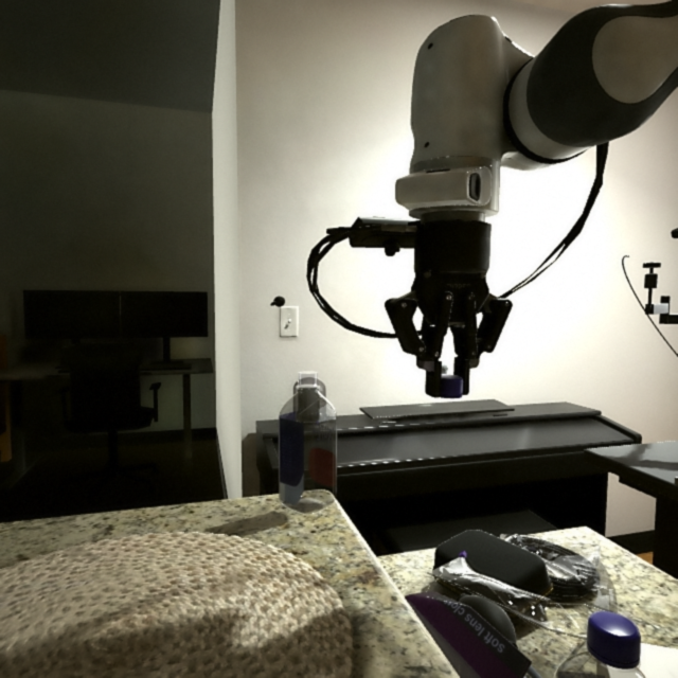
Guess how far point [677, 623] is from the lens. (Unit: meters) About 0.60 m.
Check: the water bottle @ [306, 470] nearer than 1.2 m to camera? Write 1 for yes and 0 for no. 1
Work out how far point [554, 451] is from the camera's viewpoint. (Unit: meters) About 1.74 m.
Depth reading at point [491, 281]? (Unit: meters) About 2.10 m.
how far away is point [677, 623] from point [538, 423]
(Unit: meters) About 1.40 m.
